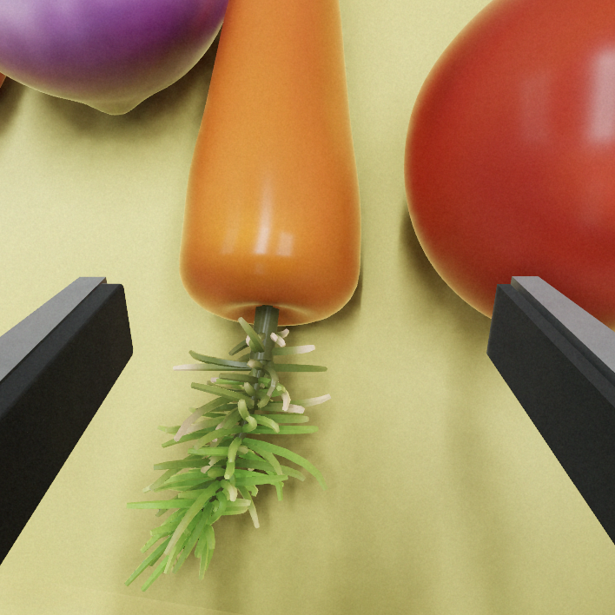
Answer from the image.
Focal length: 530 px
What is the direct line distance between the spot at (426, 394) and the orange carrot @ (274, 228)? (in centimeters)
6.5

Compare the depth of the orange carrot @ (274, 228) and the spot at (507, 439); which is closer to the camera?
orange carrot @ (274, 228)

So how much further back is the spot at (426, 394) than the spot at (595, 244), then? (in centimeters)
5.9

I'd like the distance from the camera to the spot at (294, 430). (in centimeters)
12.8

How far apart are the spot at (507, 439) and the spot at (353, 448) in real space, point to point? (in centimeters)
4.1

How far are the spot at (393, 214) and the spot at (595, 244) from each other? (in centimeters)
7.5

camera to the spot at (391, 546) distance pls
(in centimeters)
14.1

